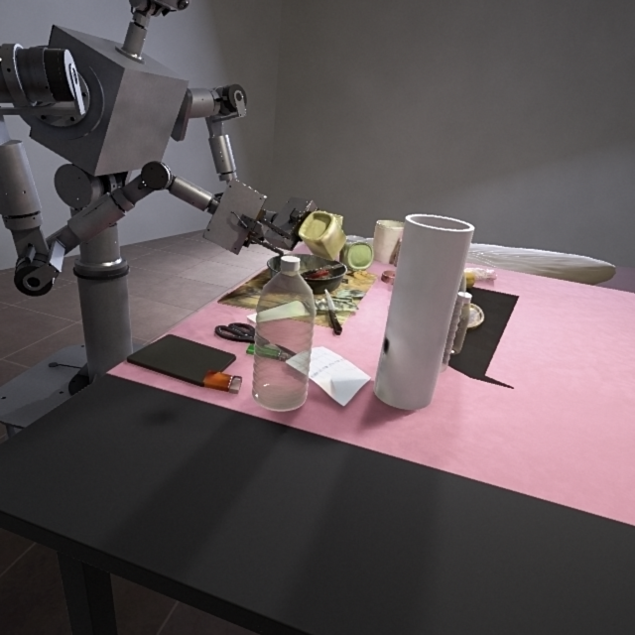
Along the camera's viewing axis, the creased white paper near (x=324, y=362) is 82.1 centimeters out.
The clear water bottle near (x=275, y=365) is at a depth of 66.0 centimeters.
Of the white hollow cylinder near (x=434, y=275) and the spot at pixel (x=169, y=86), the one in front from the camera's view is the white hollow cylinder near (x=434, y=275).
The straight-line distance between the white hollow cylinder near (x=434, y=275) and the clear water bottle near (x=275, y=365) is 26.5 centimeters.
Depth comparison of the black scissors near (x=232, y=329) and the spot at pixel (x=122, y=350): the farther is the spot at pixel (x=122, y=350).
